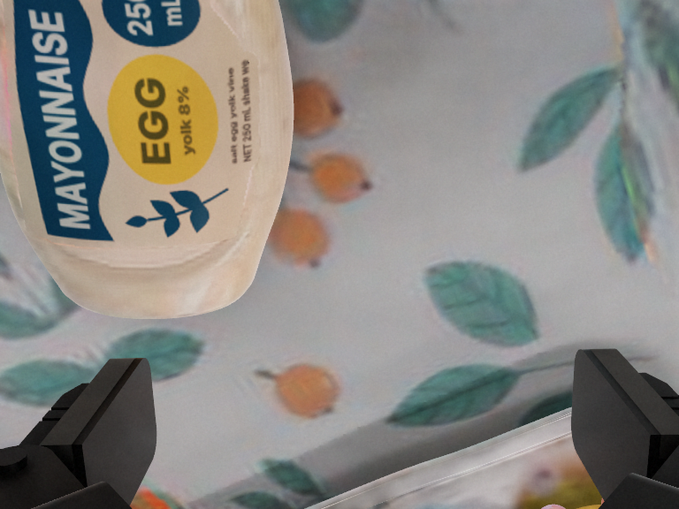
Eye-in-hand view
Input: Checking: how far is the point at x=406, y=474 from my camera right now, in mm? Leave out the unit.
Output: 254
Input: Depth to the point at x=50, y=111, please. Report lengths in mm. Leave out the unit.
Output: 157
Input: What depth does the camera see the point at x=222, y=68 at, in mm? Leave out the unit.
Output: 156
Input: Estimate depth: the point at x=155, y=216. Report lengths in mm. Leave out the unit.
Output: 170
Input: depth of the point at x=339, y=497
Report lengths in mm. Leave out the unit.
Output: 263
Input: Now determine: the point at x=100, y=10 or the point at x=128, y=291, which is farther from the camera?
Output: point at x=128, y=291
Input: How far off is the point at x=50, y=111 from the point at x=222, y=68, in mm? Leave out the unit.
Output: 38
